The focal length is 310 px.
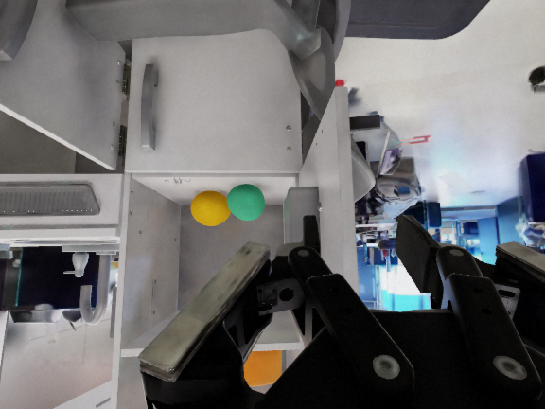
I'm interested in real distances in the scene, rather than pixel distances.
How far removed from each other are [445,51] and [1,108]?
5.379 feet

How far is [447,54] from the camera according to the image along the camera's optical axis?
1.406 metres

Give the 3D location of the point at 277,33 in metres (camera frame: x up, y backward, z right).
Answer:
(0.201, -0.363, 0.007)

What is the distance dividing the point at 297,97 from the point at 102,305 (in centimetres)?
54.0

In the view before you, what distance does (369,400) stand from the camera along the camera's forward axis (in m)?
0.063

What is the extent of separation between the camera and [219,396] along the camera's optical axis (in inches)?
2.80

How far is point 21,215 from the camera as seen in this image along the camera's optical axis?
0.420m

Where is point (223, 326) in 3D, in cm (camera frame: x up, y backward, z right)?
(-3.3, -8.4, -1.3)

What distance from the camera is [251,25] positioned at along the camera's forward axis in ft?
1.151

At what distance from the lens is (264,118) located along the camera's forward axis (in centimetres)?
45.7

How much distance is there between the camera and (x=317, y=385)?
0.068 metres

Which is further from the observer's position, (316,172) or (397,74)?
(397,74)

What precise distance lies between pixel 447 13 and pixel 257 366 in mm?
955

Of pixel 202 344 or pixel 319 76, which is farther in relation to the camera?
pixel 319 76

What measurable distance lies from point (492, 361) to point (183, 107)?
46.3cm

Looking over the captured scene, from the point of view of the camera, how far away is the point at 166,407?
7.2 cm
